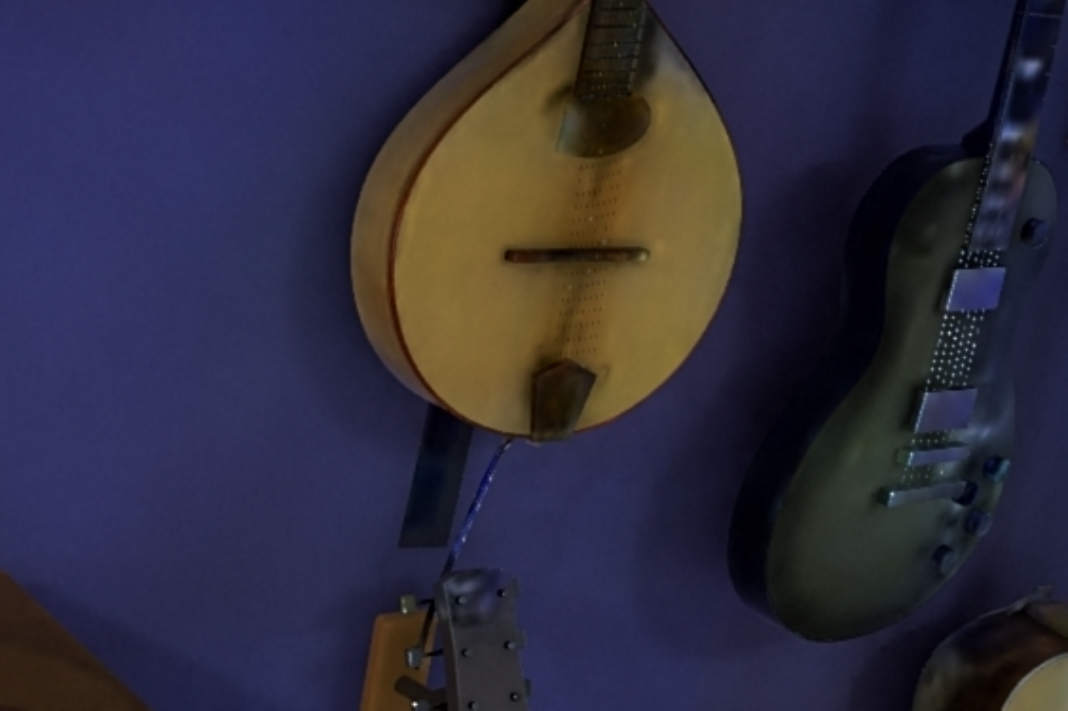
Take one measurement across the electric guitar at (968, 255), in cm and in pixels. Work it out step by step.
Actual size ≈ 53.2 cm
Edges: (809, 640), (1056, 44)
Size in pixels = √((1056 - 809)² + (640 - 44)²) = 645 px
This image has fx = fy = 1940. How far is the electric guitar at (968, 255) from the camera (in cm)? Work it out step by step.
Distance from the camera = focal length · actual size / size in pixels = 1940 · 53.2 / 645 = 160.0 cm
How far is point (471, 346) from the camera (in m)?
1.40
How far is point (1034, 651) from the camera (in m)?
1.89
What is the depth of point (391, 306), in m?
1.35
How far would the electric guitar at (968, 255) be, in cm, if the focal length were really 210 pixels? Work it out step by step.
Distance from the camera = focal length · actual size / size in pixels = 210 · 53.2 / 645 = 17.3 cm
